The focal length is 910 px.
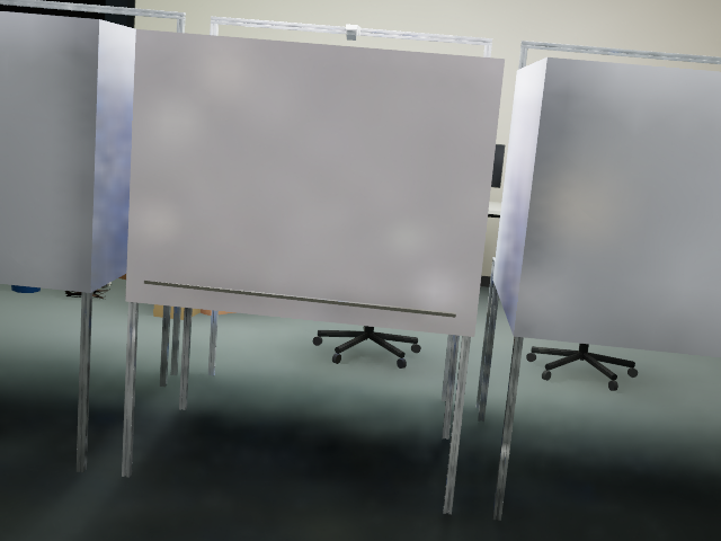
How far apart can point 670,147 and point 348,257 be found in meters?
1.139

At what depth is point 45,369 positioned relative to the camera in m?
4.525

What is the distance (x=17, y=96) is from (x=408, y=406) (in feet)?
7.592

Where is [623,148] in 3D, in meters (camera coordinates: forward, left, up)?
(3.009, -0.874, 0.406)

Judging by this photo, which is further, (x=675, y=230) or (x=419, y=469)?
(x=419, y=469)

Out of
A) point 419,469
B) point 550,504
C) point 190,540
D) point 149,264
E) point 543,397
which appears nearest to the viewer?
point 190,540

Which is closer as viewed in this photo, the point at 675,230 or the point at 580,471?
the point at 675,230

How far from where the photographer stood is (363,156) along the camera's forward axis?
3086 millimetres

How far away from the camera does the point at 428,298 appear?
3.152 metres

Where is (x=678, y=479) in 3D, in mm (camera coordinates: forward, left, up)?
(3817, -1342, -881)

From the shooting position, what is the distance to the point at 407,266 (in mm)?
3139

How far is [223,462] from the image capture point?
3579 millimetres

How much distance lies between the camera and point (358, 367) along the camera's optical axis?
16.449ft

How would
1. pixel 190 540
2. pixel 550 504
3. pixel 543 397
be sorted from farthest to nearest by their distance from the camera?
pixel 543 397 → pixel 550 504 → pixel 190 540

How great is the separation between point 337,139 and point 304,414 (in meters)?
1.593

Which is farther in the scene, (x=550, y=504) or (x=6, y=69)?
(x=550, y=504)

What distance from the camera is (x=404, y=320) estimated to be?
124.90 inches

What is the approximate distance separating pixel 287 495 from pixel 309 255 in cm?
90.3

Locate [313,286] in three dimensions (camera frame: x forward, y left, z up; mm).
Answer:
(3180, 164, -57)

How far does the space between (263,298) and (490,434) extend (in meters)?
1.492

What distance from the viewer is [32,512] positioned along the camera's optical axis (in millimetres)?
3037

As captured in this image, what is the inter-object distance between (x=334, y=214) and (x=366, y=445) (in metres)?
1.217

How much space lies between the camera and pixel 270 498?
3297 mm
